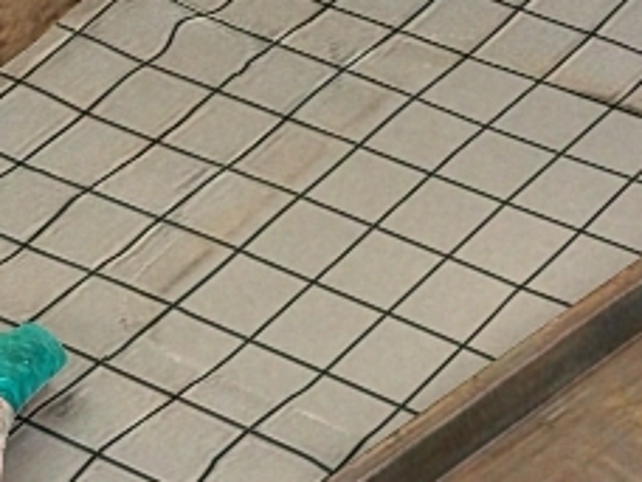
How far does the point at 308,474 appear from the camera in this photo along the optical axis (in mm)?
1271

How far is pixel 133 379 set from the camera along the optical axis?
131.4cm

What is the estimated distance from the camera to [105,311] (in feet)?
4.424

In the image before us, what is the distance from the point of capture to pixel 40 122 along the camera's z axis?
145.4cm

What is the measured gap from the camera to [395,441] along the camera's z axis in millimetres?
1258

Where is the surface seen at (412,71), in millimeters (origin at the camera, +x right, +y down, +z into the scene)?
(41, -76, 1492)

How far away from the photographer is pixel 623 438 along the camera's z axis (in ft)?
4.224

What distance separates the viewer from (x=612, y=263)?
1381 millimetres

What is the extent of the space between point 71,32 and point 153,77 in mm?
48

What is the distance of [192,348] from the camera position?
52.40 inches

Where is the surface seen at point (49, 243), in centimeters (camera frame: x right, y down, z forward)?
(-11.4, 0.1, 138.4)

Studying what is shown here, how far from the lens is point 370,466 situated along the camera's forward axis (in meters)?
1.247

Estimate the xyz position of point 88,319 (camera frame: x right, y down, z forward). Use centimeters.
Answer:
(-9.4, 3.2, 134.4)
